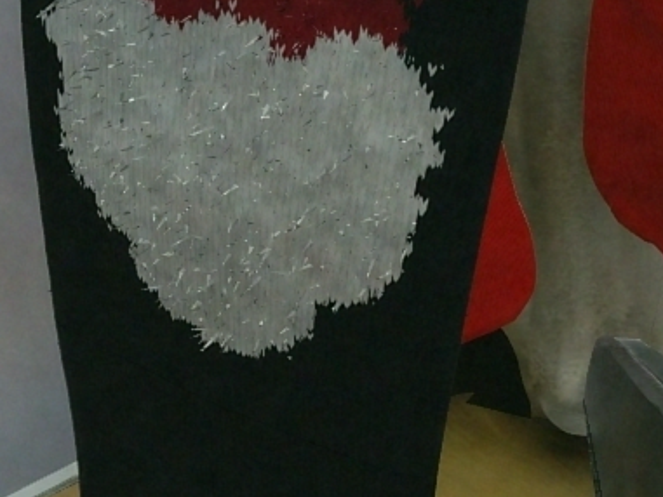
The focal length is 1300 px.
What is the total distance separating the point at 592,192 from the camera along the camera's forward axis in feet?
1.656

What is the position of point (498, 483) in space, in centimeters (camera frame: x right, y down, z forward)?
(7.1, 10.0, 55.5)

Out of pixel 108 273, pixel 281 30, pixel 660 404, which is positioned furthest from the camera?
pixel 108 273

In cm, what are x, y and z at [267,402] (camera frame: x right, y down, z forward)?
(-0.9, 2.1, 18.1)

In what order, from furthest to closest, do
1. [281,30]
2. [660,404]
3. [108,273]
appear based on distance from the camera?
[108,273]
[281,30]
[660,404]

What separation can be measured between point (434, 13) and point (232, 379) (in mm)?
64

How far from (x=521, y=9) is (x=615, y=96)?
30.4cm

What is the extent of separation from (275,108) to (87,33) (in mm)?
28

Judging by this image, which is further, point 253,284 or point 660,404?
point 253,284

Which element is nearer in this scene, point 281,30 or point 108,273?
point 281,30

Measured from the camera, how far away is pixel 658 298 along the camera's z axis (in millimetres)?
520

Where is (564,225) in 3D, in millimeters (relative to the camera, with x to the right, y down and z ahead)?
(91, -9, 512)

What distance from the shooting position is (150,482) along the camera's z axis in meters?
0.210

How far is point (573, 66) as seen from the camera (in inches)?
18.95

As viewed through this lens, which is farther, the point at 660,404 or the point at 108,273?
the point at 108,273

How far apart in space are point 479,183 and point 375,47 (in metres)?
0.020

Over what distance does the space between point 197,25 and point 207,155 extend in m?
0.017

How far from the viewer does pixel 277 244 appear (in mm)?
164

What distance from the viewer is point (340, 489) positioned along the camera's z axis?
0.609 ft

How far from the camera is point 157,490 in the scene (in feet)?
0.690

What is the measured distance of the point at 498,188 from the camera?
0.421 m

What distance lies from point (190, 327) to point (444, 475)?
0.394 metres

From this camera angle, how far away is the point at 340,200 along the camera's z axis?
6.20 inches
